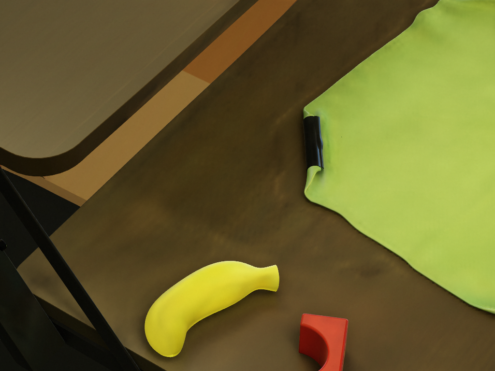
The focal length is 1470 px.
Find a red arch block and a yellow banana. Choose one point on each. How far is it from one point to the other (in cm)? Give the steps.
Red arch block: pixel (316, 329), depth ≈ 88.3 cm
Yellow banana: pixel (216, 291), depth ≈ 90.9 cm
Offset across the image ≈ 6.4 cm
Depth offset = 90.9 − 88.3 = 2.6 cm
Total distance = √(offset across the image² + depth offset²) = √(6.4² + 2.6²) = 6.9 cm
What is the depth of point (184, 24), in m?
0.924
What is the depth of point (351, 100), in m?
1.062
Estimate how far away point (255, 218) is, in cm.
98.4
